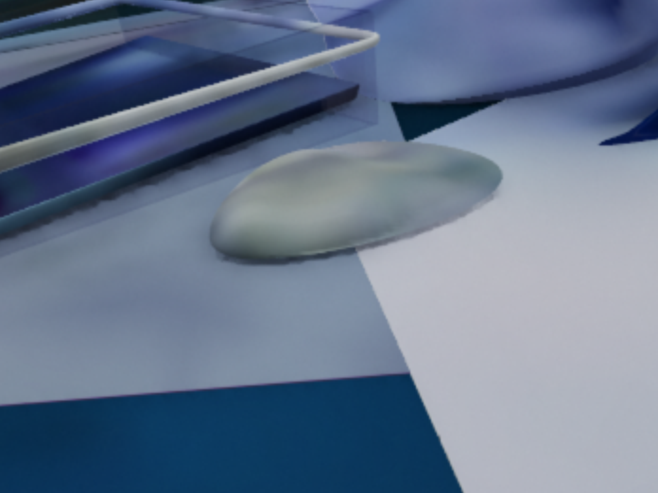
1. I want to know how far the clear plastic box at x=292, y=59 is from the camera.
approximately 0.204 m
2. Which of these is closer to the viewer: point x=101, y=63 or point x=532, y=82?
point x=532, y=82
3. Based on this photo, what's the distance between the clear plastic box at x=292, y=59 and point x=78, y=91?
approximately 0.159 m
